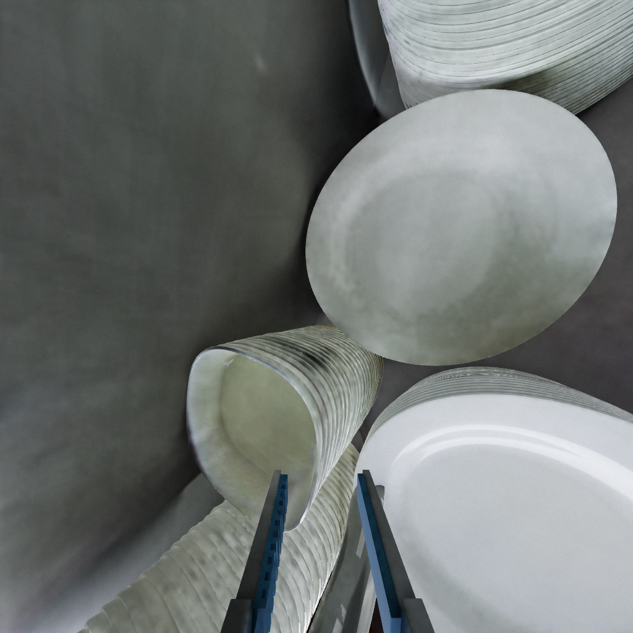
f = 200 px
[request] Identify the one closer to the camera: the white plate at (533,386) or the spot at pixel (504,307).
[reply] white plate at (533,386)
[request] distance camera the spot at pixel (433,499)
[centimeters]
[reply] 18.4
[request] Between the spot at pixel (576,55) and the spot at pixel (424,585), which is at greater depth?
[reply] spot at pixel (424,585)
